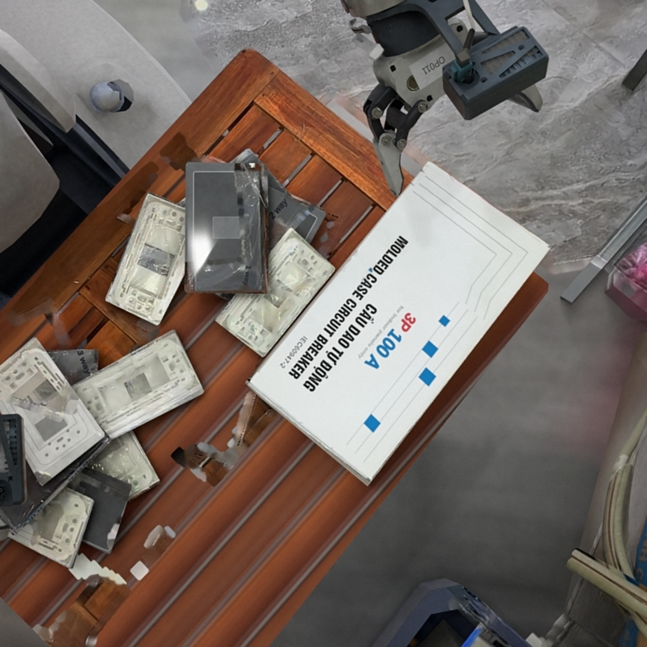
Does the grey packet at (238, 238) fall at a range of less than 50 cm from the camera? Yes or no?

no

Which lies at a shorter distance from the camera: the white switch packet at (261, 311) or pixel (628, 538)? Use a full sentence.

From the camera's viewpoint, the closer of the white switch packet at (261, 311) and pixel (628, 538) is the white switch packet at (261, 311).

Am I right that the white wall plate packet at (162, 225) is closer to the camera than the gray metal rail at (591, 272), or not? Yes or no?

yes

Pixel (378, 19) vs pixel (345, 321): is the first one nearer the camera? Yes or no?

yes

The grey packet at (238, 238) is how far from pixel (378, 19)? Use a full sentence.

The actual distance between pixel (378, 19) and the grey packet at (238, 238) is close to 32.7 cm.

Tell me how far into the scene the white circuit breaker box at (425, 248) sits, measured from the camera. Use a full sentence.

By my estimate, the white circuit breaker box at (425, 248) is 86.5 cm from the camera.

